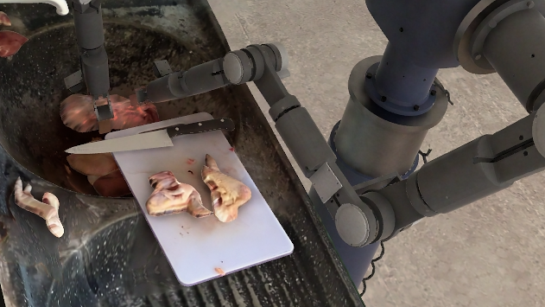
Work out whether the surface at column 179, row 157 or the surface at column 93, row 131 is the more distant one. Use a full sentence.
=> Comparing the surface at column 93, row 131 and the surface at column 179, row 157, the more distant object is the surface at column 93, row 131.
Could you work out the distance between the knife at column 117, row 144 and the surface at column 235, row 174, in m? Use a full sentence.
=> The direct distance between the knife at column 117, row 144 and the surface at column 235, row 174 works out to 0.21 metres.
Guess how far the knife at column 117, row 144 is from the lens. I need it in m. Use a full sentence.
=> The camera is separated from the knife at column 117, row 144 by 1.60 metres.
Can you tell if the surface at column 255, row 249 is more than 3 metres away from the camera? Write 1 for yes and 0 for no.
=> 0
